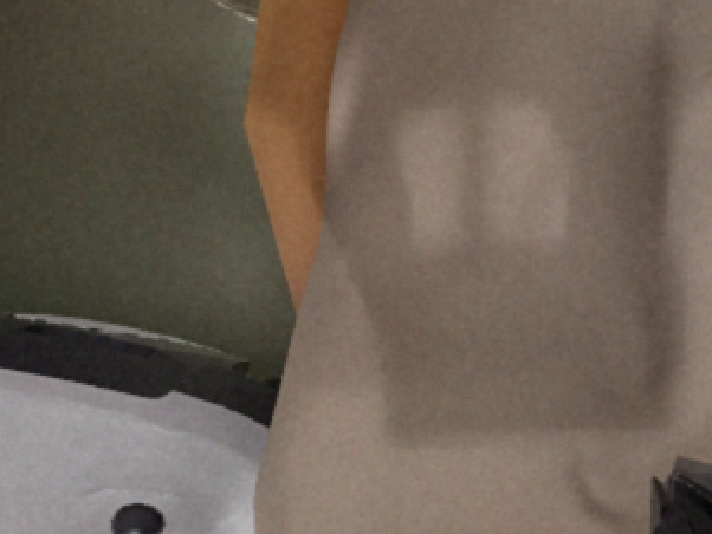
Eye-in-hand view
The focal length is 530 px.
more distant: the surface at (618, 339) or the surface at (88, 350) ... surface at (88, 350)
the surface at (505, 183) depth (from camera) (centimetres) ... 12.1
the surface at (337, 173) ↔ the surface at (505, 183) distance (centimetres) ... 3.9
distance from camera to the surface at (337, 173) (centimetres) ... 12.9
